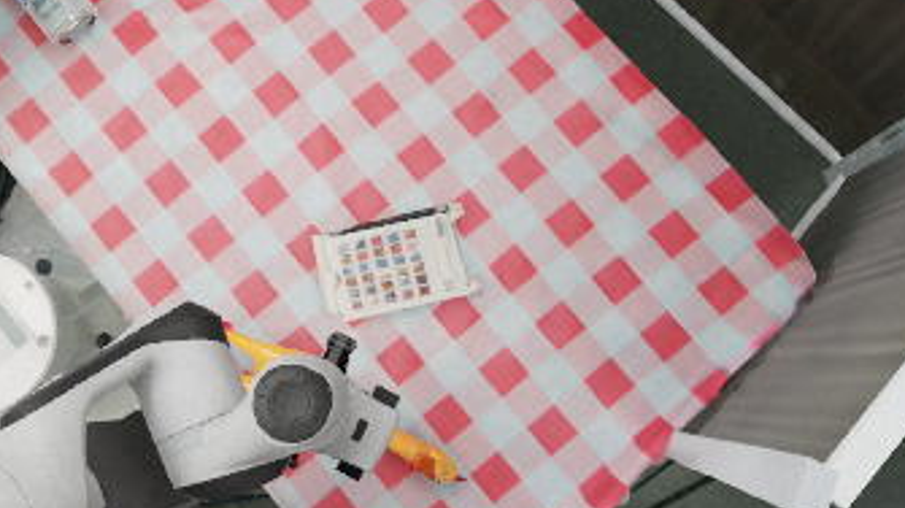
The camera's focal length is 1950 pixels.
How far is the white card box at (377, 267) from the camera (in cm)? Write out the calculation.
Physical size ≈ 16.1 cm
Endpoints: (322, 280), (461, 248)
Apparent size = sqrt((461 - 322)^2 + (280 - 248)^2) = 143 px
Distance from the camera = focal length * physical size / apparent size = 1950 * 16.1 / 143 = 219.5 cm
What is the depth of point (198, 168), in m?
2.25
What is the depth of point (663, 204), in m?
2.17
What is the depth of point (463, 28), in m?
2.23
